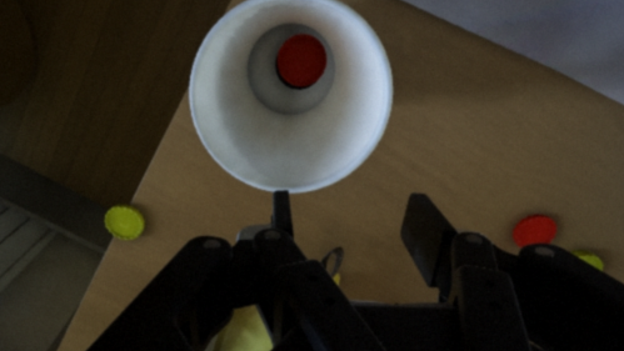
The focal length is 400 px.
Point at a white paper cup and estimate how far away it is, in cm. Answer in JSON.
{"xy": [308, 146], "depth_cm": 23.8}
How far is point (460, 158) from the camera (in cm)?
30.6
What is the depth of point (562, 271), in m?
0.109
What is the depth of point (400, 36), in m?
0.269
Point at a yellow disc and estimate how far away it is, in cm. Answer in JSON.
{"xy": [121, 217], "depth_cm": 33.7}
